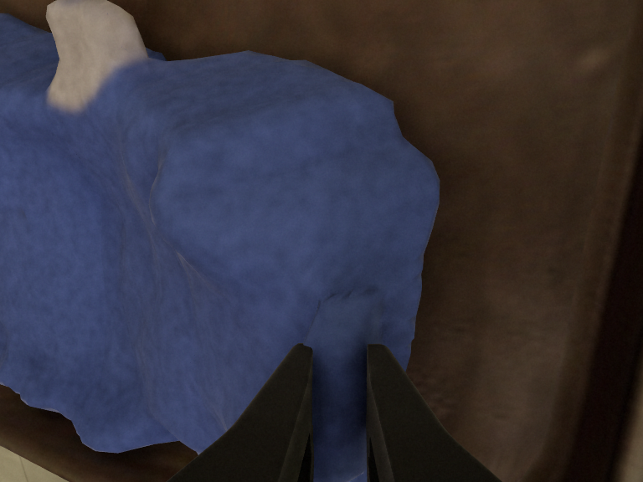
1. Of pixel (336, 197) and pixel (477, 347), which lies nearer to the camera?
pixel (336, 197)
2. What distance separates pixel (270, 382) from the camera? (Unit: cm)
9.6
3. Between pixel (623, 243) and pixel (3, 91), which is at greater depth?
pixel (3, 91)
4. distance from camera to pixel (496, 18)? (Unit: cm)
14.6
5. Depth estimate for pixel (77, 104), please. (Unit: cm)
16.6
